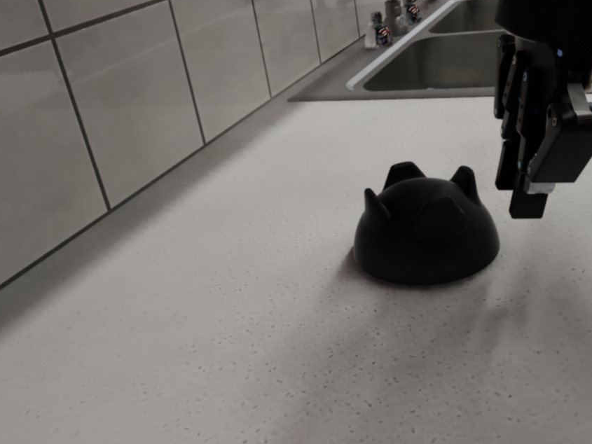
Input: Along the viewing direction, how far away is point (x=320, y=87)? A rough figure will do.
Output: Approximately 105 cm.
Input: In this image, is point (x=201, y=323) over 73 cm away from the camera? Write 1 for yes and 0 for no.
Output: 0
Input: Find the depth of the black bowl seen at (x=406, y=235). A rough figure will do.
Output: 50 cm.
Input: Point (x=468, y=52) and point (x=359, y=130): which is further from the camera?
Output: Probably point (x=468, y=52).
Input: Point (x=519, y=187) vs point (x=419, y=62): is the first one nearer the camera? Write 1 for yes and 0 for no.
Output: 1
Input: How far is point (x=534, y=389) from me, looking through this camera? A rough figure will do.
Output: The depth is 39 cm.
Input: how far is point (x=468, y=52) from the black bowl seen at (x=406, y=235) in real life
A rough figure will do.
Output: That's roughly 88 cm.
